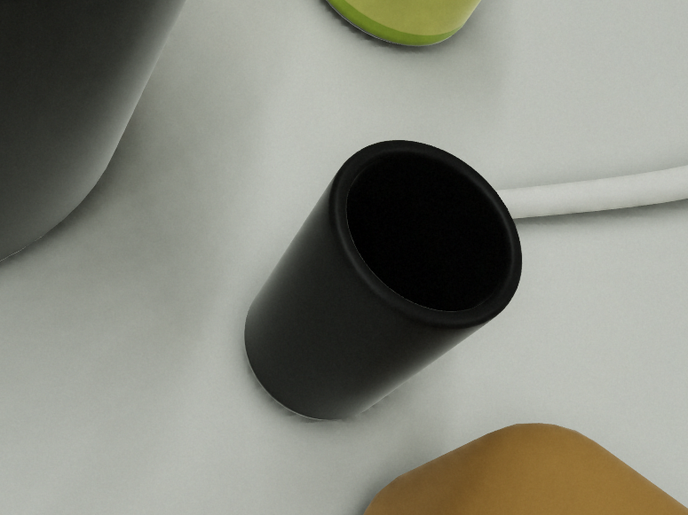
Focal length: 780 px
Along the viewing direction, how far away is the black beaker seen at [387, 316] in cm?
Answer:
~10.0 centimeters.
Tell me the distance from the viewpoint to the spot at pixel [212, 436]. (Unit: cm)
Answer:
~12.2 centimeters.
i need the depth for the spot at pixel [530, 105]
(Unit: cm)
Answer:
~19.3 centimeters.
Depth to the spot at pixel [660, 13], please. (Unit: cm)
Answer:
~23.7 centimeters.
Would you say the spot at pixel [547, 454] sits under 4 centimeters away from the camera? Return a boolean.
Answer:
False
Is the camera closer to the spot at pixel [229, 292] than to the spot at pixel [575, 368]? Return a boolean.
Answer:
True
